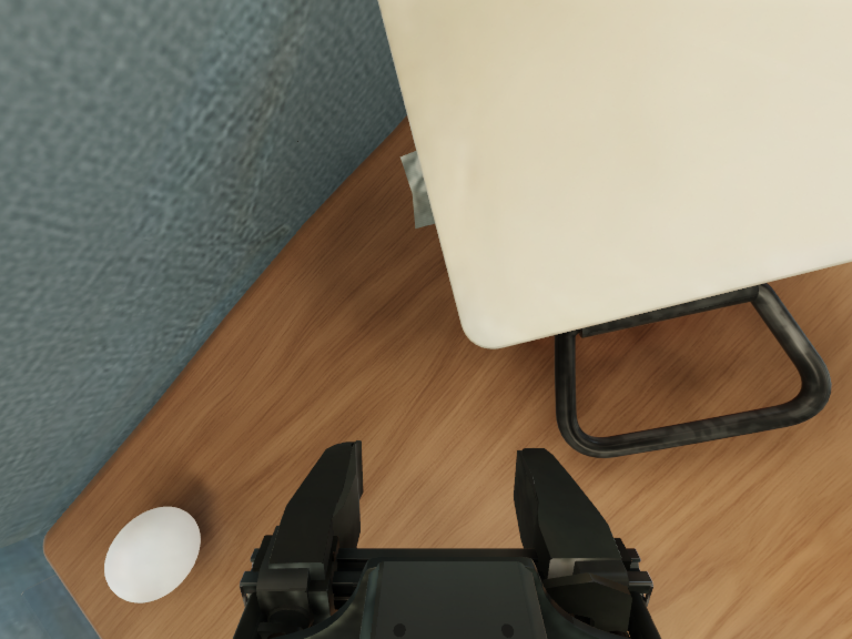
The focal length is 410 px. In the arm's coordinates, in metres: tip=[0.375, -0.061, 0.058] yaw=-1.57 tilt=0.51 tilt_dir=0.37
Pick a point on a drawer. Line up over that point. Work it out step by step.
Drawer: at (787, 326)
Where the gripper would land: (465, 426)
Offset right in the picture ≈ 0.125 m
Offset up in the picture ≈ 0.048 m
Picture right, in the arm's axes = (cos(yaw), sin(yaw)) = (cos(-1.57), sin(-1.57)) = (0.001, -1.000)
Picture up, in the arm's axes = (-sin(yaw), cos(yaw)) = (1.000, 0.001)
Move = offset right × picture right + offset up × picture up = 0.125 × (0.001, -1.000) + 0.048 × (1.000, 0.001) = (0.048, -0.125) m
Target = tip + move = (0.375, -0.061) + (0.048, -0.125) = (0.423, -0.186) m
Length of the move = √(0.048² + (-0.125)²) = 0.134 m
Lined up before moving (within 0.02 m)? 0.134 ≥ 0.02, so no
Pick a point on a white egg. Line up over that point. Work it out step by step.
White egg: at (152, 575)
Where the gripper would land: (465, 426)
Offset right in the picture ≈ -0.155 m
Offset up in the picture ≈ -0.073 m
Picture right, in the arm's axes = (cos(yaw), sin(yaw)) = (cos(-1.57), sin(-1.57)) = (0.001, -1.000)
Picture up, in the arm's axes = (-sin(yaw), cos(yaw)) = (1.000, 0.001)
Move = offset right × picture right + offset up × picture up = -0.155 × (0.001, -1.000) + (-0.073) × (1.000, 0.001) = (-0.073, 0.155) m
Target = tip + move = (0.375, -0.061) + (-0.073, 0.155) = (0.302, 0.094) m
Length of the move = √((-0.073)² + 0.155²) = 0.171 m
Lined up before moving (within 0.02 m)? 0.171 ≥ 0.02, so no
